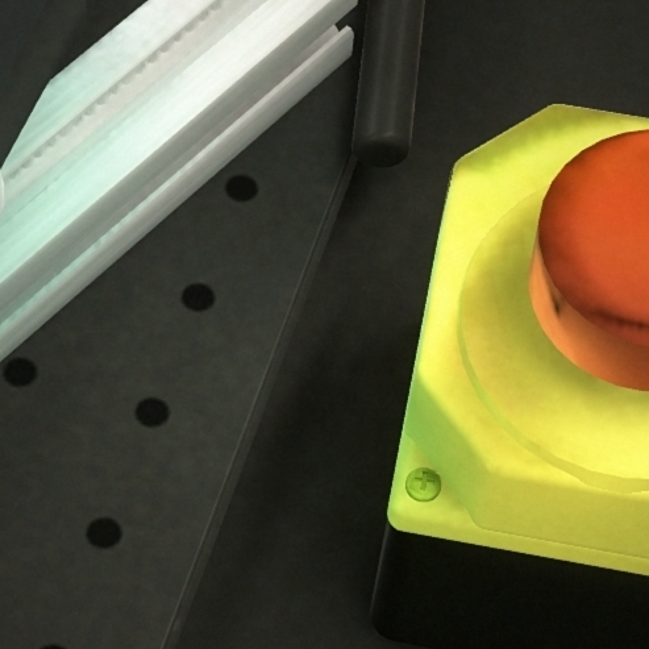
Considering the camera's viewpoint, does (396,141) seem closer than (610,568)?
No

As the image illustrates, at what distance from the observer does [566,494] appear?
0.454 meters

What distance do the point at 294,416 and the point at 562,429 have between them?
9.3 cm

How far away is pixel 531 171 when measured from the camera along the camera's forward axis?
0.483 m

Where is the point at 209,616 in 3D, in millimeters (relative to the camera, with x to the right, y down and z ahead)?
(-21, 53, 513)

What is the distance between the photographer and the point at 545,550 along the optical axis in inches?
18.54

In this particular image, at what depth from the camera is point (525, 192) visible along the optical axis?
18.93 inches

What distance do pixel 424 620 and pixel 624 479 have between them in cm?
6.7

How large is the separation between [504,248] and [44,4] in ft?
0.316

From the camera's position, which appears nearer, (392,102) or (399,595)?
(399,595)

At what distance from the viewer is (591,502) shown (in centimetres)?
45.5

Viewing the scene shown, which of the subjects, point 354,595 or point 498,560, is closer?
point 498,560

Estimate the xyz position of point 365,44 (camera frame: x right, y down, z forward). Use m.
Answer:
(0.008, -0.054, 0.555)

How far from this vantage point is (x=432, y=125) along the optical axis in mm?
573

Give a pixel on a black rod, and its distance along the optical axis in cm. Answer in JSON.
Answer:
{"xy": [387, 148], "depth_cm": 54.1}

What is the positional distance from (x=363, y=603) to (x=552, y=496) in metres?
0.071

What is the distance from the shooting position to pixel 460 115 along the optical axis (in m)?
0.575

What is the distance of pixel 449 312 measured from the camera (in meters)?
0.468
